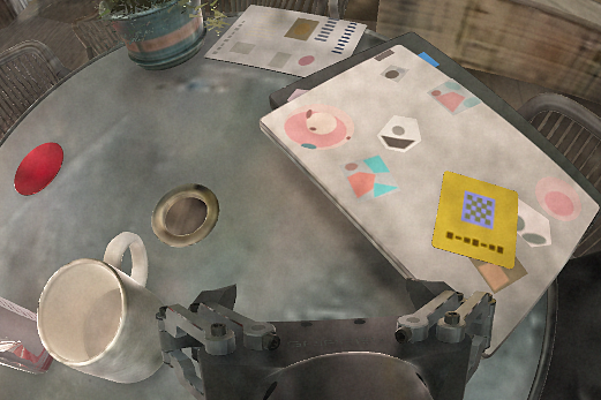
> Determine how far the end effector tips are from the white stickered slab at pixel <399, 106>. Answer in a sentence.
The fingertips are 0.232 m from the white stickered slab.
> Seen from my wrist camera, is the spot at pixel <478, 281> above or below my line, and how far? Answer in a sentence.
Jog 0.021 m down.
> In this wrist-cam shot, is the white cup right of the fingers?
No.
> Looking at this frame, how far are the fingertips from the white paper sheet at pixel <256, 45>? Tell me briefly.
Around 0.416 m, I'd say.
> Moving forward 0.05 m along where it's aimed, does the hand stay short of the white cup?
Yes.
